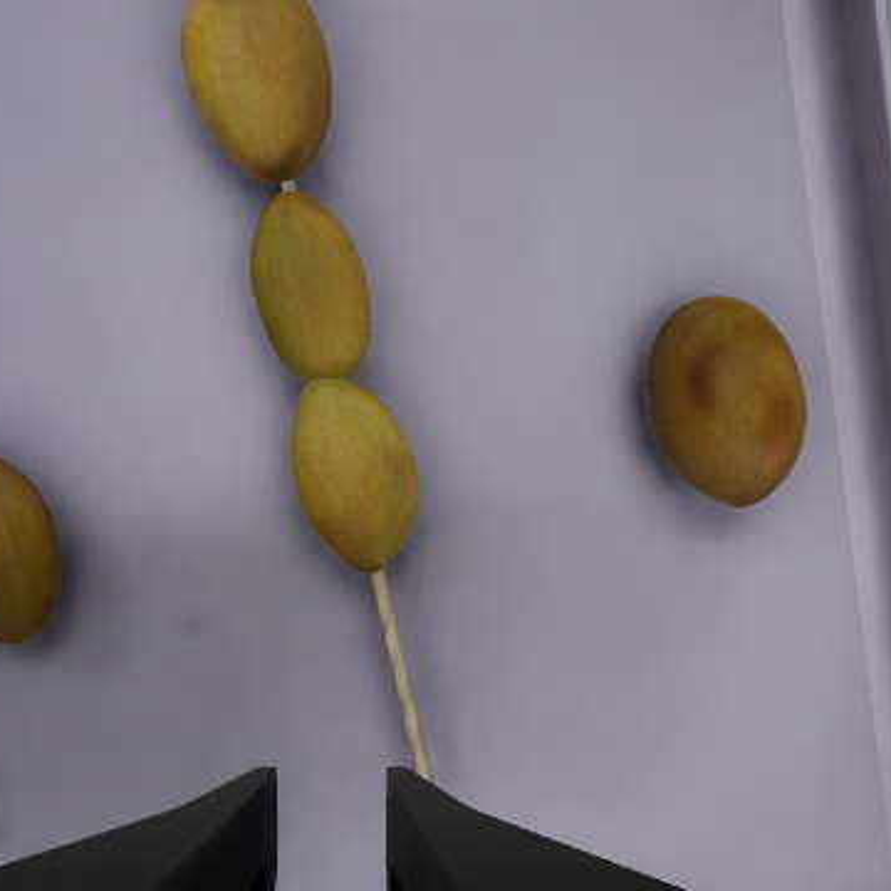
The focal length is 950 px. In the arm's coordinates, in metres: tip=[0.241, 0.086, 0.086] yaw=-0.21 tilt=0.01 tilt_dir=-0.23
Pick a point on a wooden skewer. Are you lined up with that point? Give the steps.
Wooden skewer: pixel (387, 622)
Spot straight below the gripper: (338, 631)
Gap right in the image ≈ 0.010 m
Gap up in the image ≈ 0.006 m
Image right, in the arm's axes = (cos(yaw), sin(yaw)) = (cos(-0.21), sin(-0.21)) = (0.978, -0.208)
Image up, in the arm's axes = (-sin(yaw), cos(yaw)) = (0.208, 0.978)
Move = gap right * image right + gap up * image up = 0.010 * (0.978, -0.208) + 0.006 * (0.208, 0.978) = (0.011, 0.004) m
Target = tip + move = (0.241, 0.086) + (0.011, 0.004) = (0.252, 0.090) m
Distance to move = sqrt(0.011^2 + 0.004^2) = 0.012 m
Lined up (within 0.02 m)? 0.012 < 0.02, so yes
